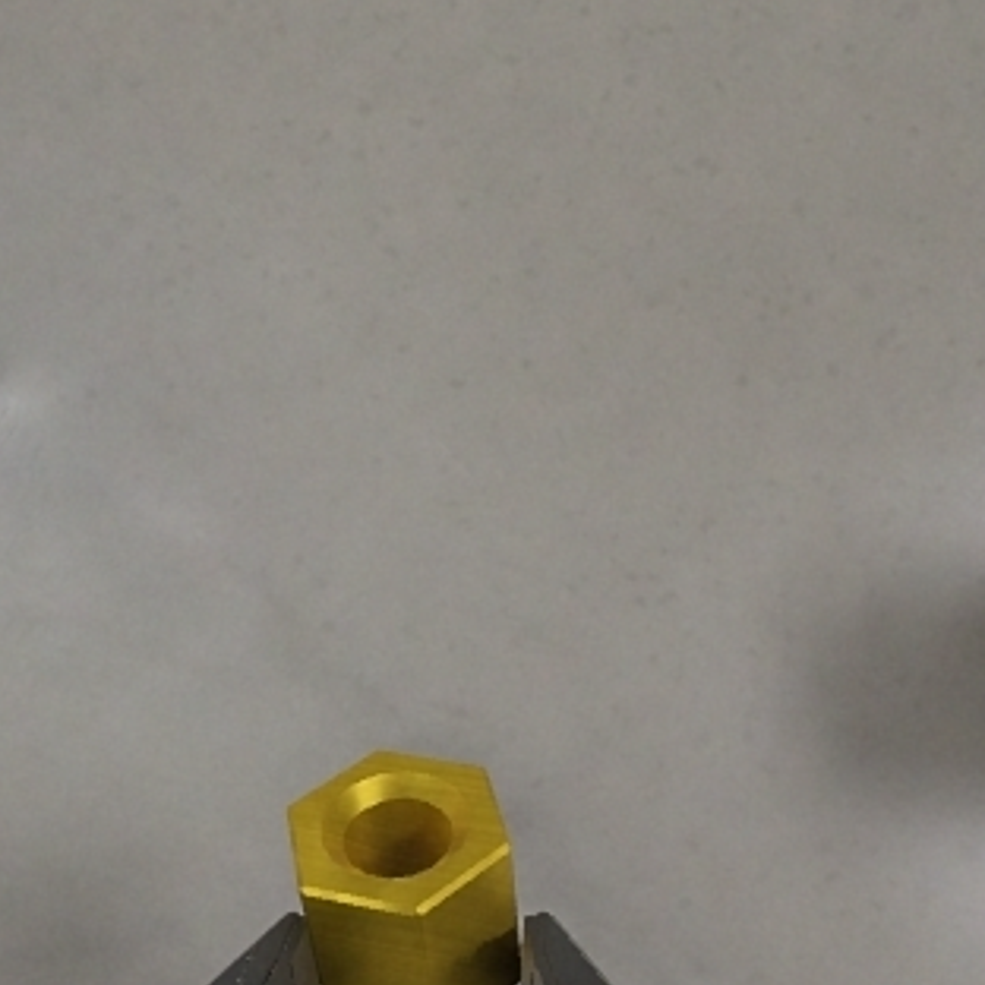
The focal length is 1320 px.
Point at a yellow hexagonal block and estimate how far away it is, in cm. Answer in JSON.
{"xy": [367, 888], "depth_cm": 13.0}
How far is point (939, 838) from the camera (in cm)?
26.3
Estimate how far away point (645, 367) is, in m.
0.273
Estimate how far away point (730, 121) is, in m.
0.279
